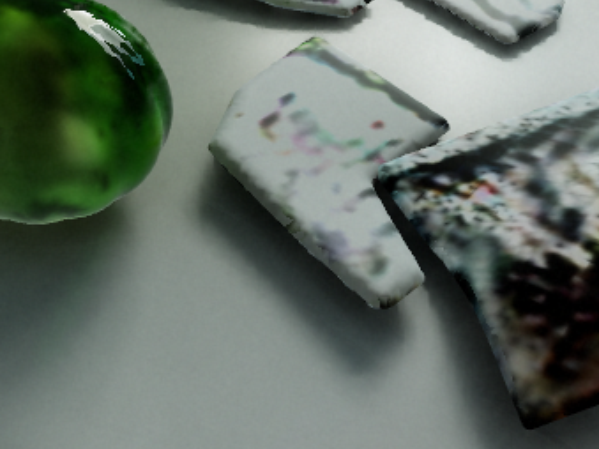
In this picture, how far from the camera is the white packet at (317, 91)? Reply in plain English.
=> From where the picture was taken, the white packet at (317, 91) is about 23.1 cm away.
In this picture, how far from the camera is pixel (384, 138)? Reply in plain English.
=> From where the picture was taken, pixel (384, 138) is about 21.7 cm away.
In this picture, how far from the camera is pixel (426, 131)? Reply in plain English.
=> From where the picture was taken, pixel (426, 131) is about 22.4 cm away.
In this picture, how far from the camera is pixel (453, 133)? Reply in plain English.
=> From where the picture was taken, pixel (453, 133) is about 23.7 cm away.
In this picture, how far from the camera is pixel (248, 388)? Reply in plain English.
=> From where the picture was taken, pixel (248, 388) is about 15.3 cm away.
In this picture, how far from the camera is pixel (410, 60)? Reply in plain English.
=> From where the picture was taken, pixel (410, 60) is about 27.1 cm away.
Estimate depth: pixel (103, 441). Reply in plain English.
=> The distance from the camera to pixel (103, 441) is 14.1 cm.
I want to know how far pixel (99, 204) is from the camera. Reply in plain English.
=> The range from the camera to pixel (99, 204) is 17.2 cm.
